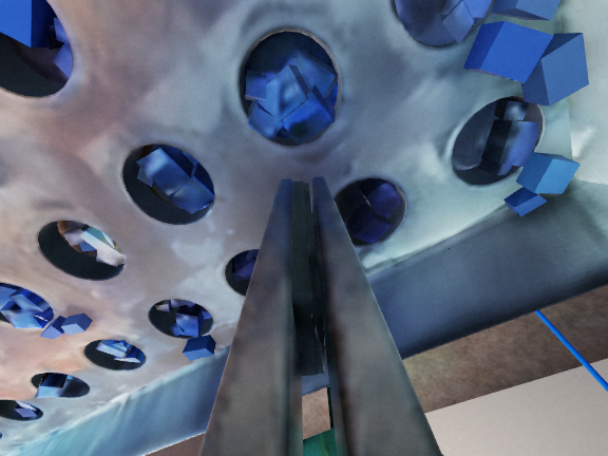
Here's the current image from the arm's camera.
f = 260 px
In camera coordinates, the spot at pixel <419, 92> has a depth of 86 mm.
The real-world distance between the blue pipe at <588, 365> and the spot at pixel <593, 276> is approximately 1578 mm.
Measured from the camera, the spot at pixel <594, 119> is 84 mm away.
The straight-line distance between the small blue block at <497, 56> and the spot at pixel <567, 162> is 51 mm.
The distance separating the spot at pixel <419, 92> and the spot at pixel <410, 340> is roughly 91 mm.
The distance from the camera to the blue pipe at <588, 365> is 1038 mm.
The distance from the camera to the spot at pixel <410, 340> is 99 mm.
